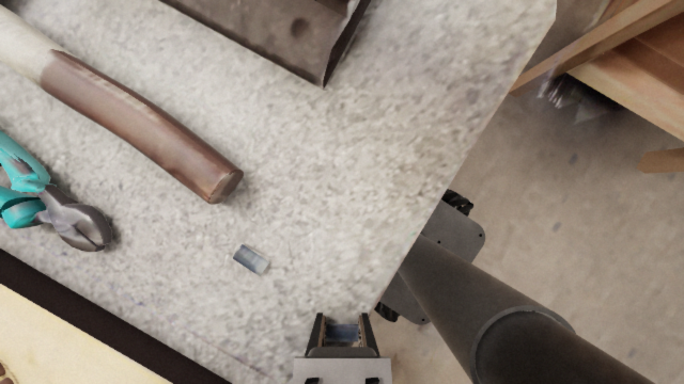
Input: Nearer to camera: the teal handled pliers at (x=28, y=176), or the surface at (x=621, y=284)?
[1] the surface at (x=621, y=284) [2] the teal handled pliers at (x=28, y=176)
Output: [2]
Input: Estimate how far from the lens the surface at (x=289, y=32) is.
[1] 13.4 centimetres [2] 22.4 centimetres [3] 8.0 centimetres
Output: [1]
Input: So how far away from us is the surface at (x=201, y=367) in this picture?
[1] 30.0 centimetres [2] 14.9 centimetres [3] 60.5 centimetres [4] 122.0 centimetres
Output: [2]
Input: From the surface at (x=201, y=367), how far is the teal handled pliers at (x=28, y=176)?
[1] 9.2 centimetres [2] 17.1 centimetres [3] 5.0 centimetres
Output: [2]
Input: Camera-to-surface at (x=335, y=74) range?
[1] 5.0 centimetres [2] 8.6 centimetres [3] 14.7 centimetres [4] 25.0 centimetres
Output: [3]
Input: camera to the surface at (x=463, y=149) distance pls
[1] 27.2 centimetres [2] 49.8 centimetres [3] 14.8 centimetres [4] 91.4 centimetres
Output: [3]
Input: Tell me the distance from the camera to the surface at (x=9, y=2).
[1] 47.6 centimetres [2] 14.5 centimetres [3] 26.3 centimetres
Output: [2]
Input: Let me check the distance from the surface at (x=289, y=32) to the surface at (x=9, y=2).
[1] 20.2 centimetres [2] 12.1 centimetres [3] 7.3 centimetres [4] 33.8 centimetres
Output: [1]
